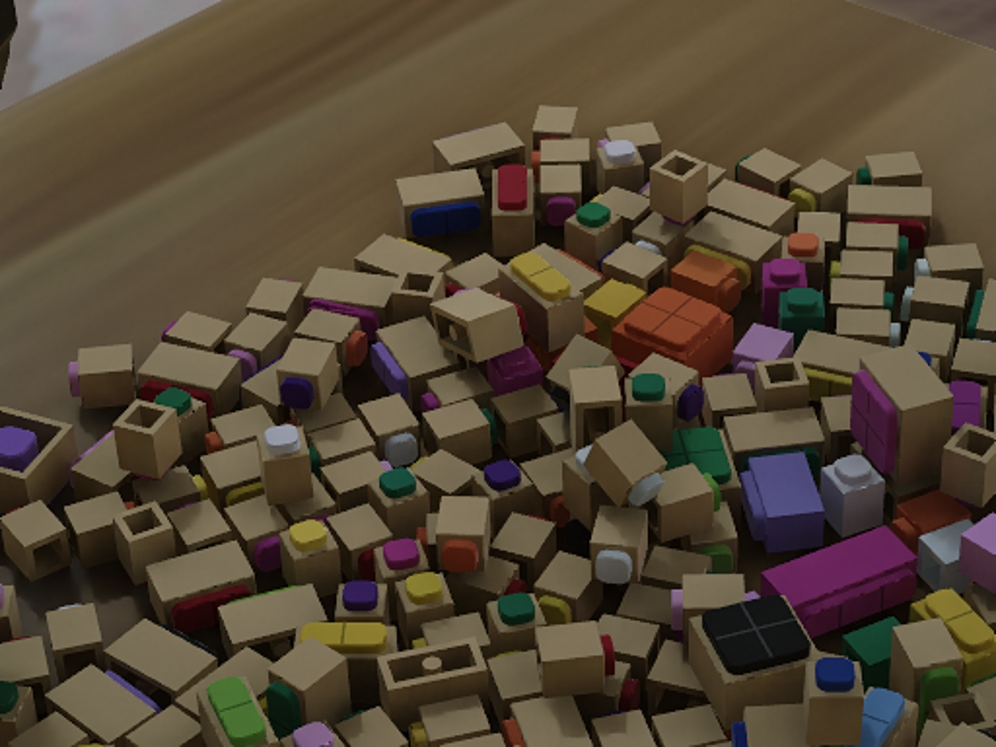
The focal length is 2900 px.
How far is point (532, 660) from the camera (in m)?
0.46
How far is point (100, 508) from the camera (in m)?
0.49
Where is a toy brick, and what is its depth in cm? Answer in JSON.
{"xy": [512, 226], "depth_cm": 55.2}
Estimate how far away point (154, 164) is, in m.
0.59
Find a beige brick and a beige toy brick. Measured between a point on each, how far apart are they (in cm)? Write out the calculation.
Beige brick: at (895, 382), depth ≈ 48.2 cm
Beige toy brick: at (316, 561), depth ≈ 47.6 cm
Gap in the image plane ≈ 10.0 cm
Depth gap = 48.2 - 47.6 = 0.6 cm
Distance = √(gap in the image plane² + depth gap²) = √(10.0² + 0.6²) = 10.0 cm
